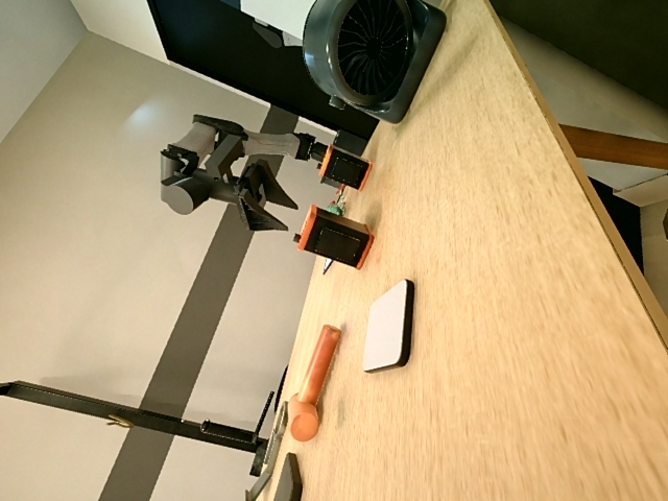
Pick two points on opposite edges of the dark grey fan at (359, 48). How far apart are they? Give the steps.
Real size ≈ 18.8 cm
Endpoints: (302, 31), (427, 68)
Apparent size = sqrt((427 - 302)^2 + (68 - 31)^2) = 130 px
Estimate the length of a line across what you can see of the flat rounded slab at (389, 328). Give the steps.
Real size ≈ 6.9 cm
Endpoints: (384, 371), (395, 285)
Apparent size = sqrt((395 - 384)^2 + (371 - 285)^2) = 87 px
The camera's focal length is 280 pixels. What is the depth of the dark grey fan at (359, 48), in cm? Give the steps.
Distance = focal length * real size / apparent size = 280 * 18.8 / 130 = 40.5 cm
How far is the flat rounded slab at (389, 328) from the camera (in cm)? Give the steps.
Distance = focal length * real size / apparent size = 280 * 6.9 / 87 = 22.2 cm
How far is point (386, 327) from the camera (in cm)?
23.1
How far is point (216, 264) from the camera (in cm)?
190.2
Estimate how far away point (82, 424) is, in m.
1.533
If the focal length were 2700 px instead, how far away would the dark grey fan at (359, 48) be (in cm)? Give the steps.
Distance = focal length * real size / apparent size = 2700 * 18.8 / 130 = 390.5 cm
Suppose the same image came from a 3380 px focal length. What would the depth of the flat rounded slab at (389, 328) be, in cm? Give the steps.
Distance = focal length * real size / apparent size = 3380 * 6.9 / 87 = 268.1 cm
